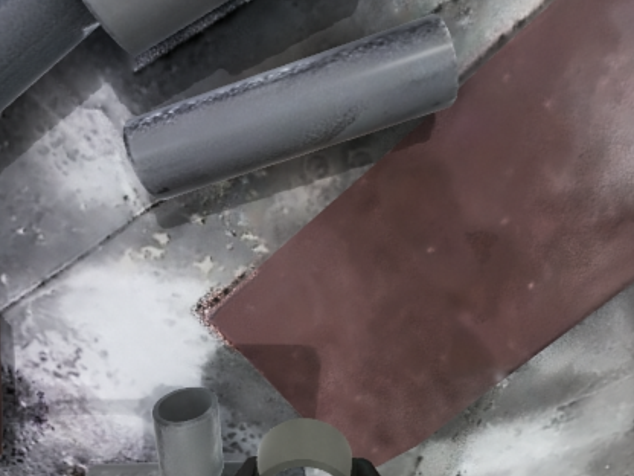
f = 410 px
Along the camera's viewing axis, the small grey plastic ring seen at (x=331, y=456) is 81 millimeters out.
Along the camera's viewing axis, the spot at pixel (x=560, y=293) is 156 millimeters out.
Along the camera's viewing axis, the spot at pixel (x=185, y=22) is 120 millimeters out.
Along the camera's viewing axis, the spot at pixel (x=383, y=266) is 154 millimeters out.
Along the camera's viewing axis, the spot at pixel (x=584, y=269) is 154 millimeters out.
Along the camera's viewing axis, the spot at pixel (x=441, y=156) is 146 millimeters out.
